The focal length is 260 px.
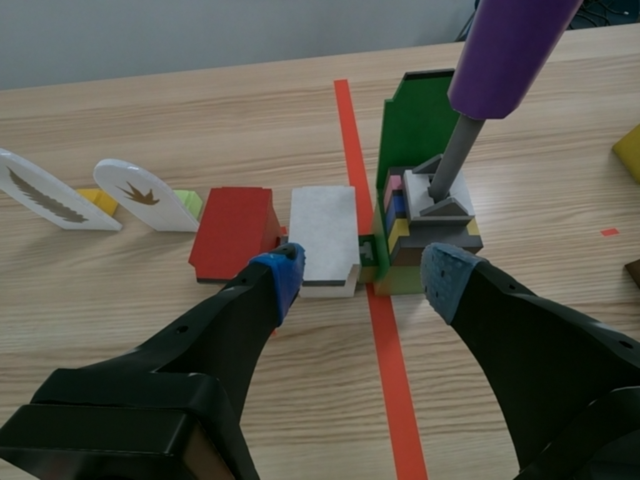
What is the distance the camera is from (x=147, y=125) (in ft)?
1.17

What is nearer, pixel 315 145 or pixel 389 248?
pixel 389 248

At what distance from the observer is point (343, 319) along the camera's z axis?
22.4 cm

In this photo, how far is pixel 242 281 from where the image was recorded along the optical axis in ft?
0.28

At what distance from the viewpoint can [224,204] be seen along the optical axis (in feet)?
0.63

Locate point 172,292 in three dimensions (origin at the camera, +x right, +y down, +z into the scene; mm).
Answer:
(-137, 49, 244)

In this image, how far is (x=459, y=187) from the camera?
145mm

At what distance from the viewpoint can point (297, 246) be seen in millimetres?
108

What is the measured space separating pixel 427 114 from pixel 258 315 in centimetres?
14.7

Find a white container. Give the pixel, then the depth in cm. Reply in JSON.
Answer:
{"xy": [338, 264], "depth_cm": 16.5}

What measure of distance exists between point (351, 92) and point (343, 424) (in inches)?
14.88

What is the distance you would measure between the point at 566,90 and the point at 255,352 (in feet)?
1.58

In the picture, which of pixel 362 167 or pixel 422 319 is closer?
pixel 422 319

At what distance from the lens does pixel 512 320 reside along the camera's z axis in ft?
0.24

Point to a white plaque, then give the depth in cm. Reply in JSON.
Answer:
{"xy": [155, 207], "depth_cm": 23.8}

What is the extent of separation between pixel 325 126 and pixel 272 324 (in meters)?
0.29

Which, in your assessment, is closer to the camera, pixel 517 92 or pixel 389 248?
pixel 517 92

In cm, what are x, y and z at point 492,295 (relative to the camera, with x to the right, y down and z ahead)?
(5.3, 1.7, 8.1)

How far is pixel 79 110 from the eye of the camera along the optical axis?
1.243 feet
